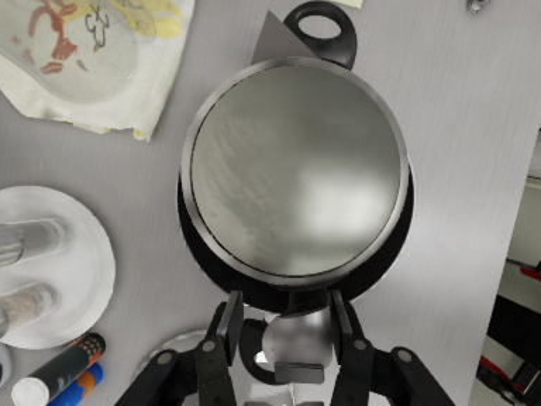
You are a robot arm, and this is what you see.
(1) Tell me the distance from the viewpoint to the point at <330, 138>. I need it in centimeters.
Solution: It's about 11.0 centimeters away.
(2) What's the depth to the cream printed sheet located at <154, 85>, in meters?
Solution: I'd say 0.350 meters.
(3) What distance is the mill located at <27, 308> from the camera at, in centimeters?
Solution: Estimated at 33.3 centimeters.
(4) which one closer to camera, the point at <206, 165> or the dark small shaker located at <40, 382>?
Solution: Closer: the point at <206, 165>
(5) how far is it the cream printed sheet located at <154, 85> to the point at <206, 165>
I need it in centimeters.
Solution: About 30.2 centimeters, straight-line.
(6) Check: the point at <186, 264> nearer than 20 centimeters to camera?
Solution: No.
